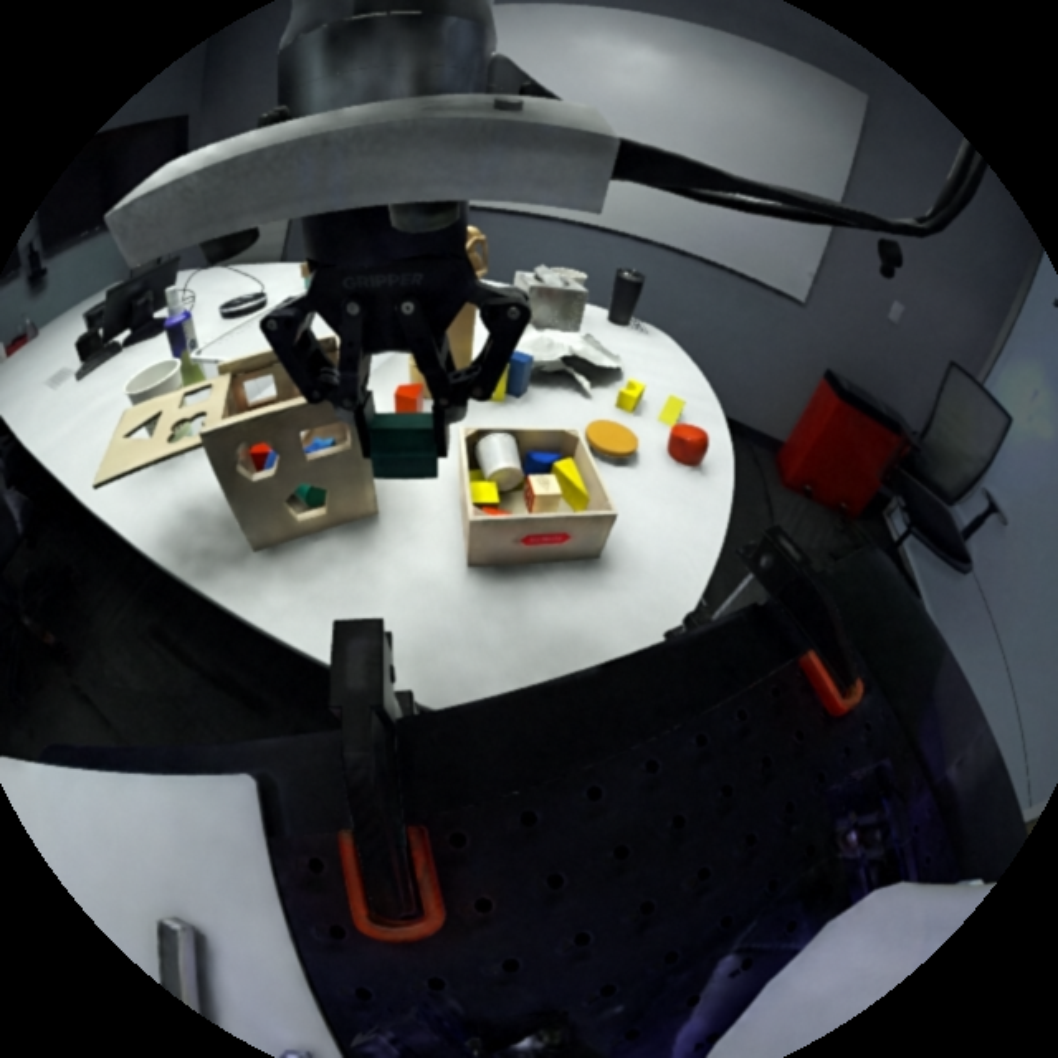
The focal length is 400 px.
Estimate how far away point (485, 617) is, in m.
0.335
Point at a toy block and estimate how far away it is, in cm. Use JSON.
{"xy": [539, 490], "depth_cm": 39.8}
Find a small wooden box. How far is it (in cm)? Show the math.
Pixel: (543, 538)
Edges: (459, 496), (611, 496)
Size in pixels = 611 − 459 = 152 px
Physical size ≈ 13.9 cm
Distance from the camera = focal length × physical size ÷ size in pixels = 400 × 13.9 ÷ 152 = 36.6 cm
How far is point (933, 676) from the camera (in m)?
0.175
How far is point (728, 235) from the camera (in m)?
1.323
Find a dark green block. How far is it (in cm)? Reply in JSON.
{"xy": [400, 455], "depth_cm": 22.3}
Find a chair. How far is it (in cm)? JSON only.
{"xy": [944, 539], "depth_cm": 96.7}
